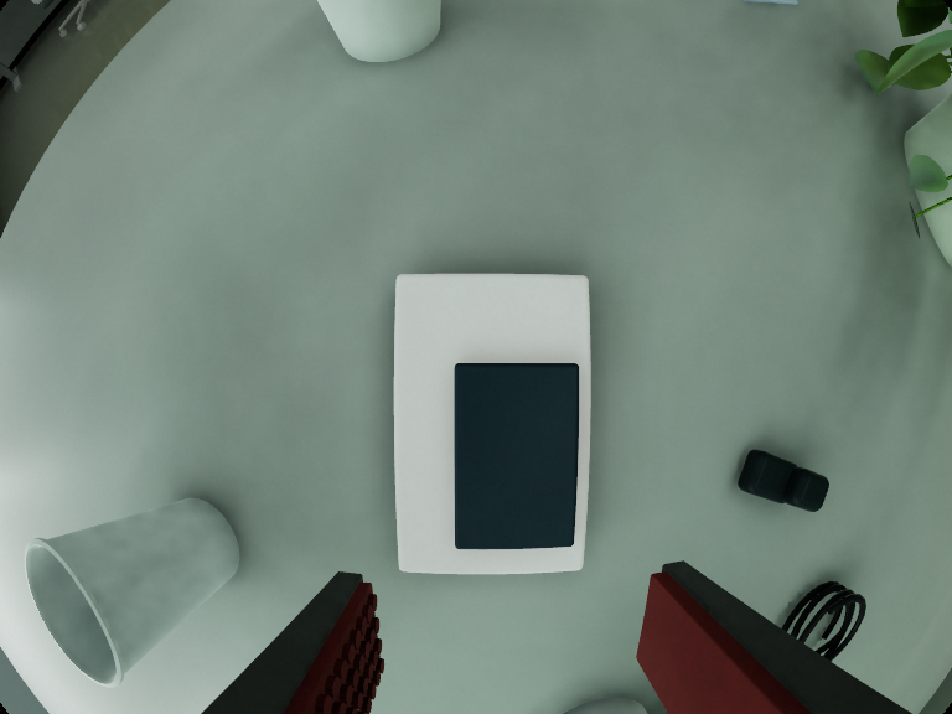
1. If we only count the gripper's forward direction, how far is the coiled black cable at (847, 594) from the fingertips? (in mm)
approximately 69 millimetres
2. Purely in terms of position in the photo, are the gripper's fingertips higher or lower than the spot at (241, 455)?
lower
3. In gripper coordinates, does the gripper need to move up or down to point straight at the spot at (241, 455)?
up
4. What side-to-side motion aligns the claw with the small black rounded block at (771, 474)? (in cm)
12.2 centimetres to the right
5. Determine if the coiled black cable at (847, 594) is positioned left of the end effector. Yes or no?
no
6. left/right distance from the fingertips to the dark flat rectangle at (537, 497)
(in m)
0.012 metres to the right
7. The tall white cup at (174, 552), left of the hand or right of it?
left
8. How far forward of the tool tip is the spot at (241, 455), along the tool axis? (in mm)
approximately 91 millimetres
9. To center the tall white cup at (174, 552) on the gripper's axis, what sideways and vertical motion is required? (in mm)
121 millimetres to the left, then 20 millimetres down
